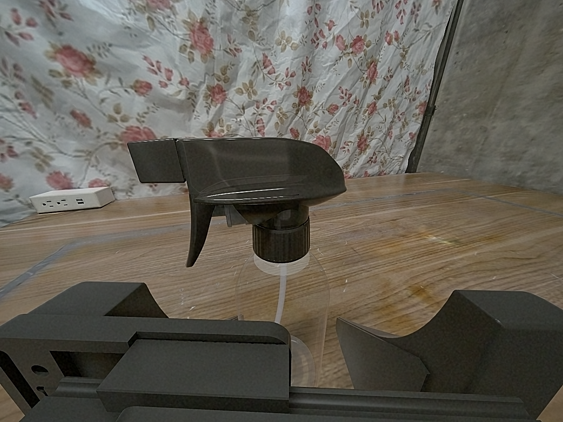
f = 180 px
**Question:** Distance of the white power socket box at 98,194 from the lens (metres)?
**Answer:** ~0.498 metres.

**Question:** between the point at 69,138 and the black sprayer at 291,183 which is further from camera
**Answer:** The point at 69,138.

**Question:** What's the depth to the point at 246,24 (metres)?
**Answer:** ~0.487 metres.

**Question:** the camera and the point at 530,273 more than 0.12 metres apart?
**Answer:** Yes.

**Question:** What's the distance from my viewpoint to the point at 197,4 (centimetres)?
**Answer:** ~42.7 centimetres.

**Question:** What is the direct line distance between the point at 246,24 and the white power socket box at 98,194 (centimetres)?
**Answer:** ~62.7 centimetres.

